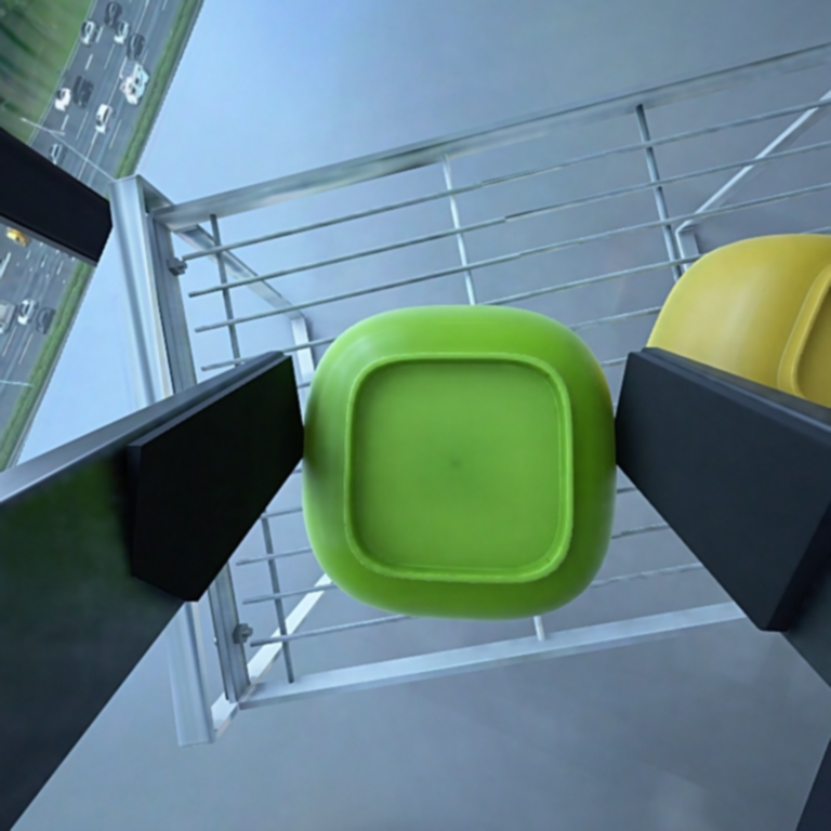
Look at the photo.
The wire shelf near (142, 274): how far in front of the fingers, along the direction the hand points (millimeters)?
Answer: 46 mm
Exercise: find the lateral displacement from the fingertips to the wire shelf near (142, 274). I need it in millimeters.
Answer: left by 115 mm
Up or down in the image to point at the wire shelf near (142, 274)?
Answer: up
